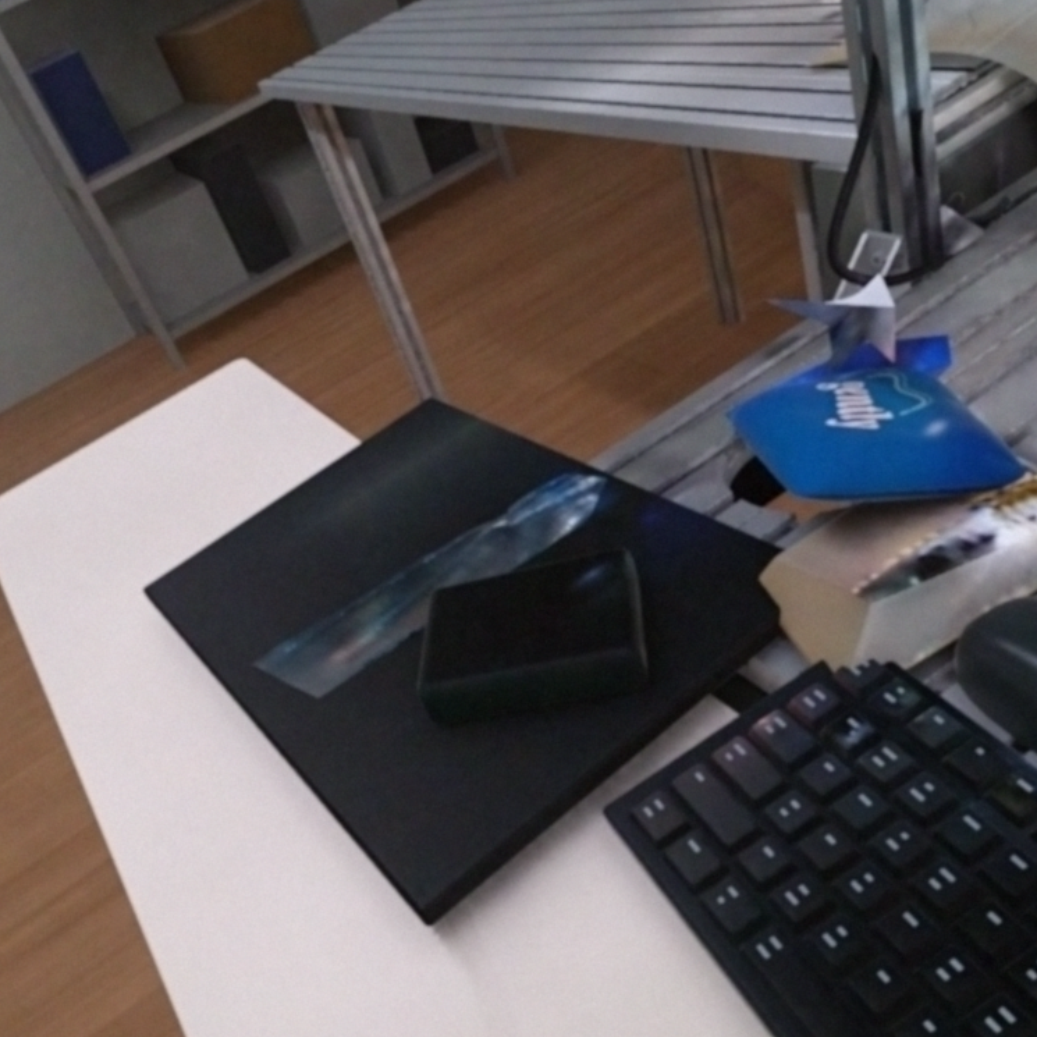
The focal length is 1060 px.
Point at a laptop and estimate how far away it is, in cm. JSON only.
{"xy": [444, 805], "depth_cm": 44.0}
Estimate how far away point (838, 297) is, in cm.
65.8
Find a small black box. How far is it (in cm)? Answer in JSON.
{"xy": [524, 614], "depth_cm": 47.7}
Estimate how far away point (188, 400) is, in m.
0.95
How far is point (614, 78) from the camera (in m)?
0.98
